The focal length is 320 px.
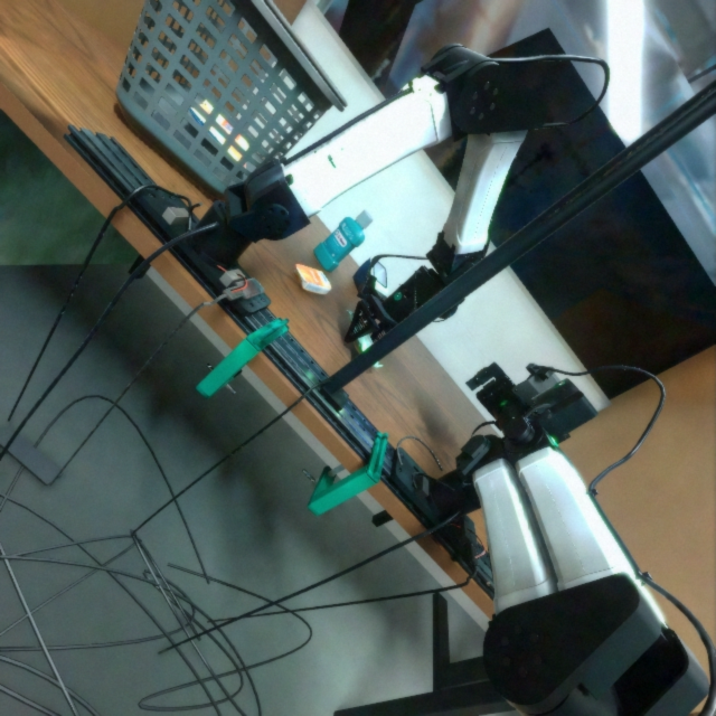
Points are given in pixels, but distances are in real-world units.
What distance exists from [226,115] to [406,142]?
1.015 feet

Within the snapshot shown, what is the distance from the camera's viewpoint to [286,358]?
446mm

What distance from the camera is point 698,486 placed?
2.569 feet

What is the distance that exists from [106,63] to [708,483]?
1558 mm

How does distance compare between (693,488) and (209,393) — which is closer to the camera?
(209,393)

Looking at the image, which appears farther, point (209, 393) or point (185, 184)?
point (185, 184)

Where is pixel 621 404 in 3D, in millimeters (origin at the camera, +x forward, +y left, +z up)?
(1126, -914, -161)

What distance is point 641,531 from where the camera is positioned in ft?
2.593

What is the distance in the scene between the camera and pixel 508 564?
322mm

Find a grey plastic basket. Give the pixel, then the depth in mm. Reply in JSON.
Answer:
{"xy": [194, 149], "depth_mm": 528}

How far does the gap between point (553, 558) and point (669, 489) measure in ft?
2.675

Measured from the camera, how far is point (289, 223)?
399 millimetres

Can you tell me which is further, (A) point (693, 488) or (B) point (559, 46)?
(B) point (559, 46)

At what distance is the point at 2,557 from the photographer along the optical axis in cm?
64.5

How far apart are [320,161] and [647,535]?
1.061 metres

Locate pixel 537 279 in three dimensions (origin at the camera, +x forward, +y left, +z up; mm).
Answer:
(1101, -609, 268)

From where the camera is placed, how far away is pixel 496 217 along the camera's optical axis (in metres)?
1.062

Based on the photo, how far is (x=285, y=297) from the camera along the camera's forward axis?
1.955 ft

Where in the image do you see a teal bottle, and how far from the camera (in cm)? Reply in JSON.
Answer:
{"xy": [333, 244], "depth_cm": 82.3}
